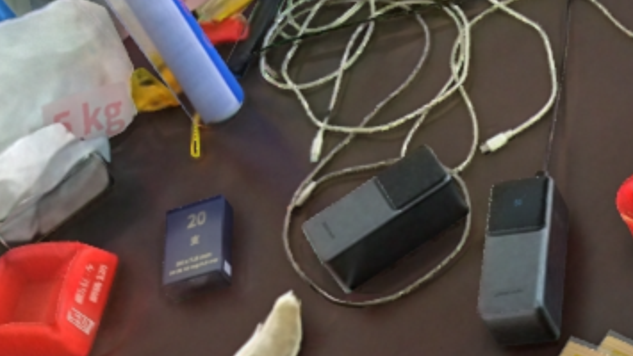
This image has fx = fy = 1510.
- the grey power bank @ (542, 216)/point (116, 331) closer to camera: grey power bank @ (542, 216)
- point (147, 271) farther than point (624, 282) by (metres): 0.2
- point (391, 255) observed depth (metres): 1.3
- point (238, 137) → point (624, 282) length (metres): 0.4
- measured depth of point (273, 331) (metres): 1.2
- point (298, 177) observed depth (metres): 1.4
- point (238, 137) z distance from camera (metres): 1.4
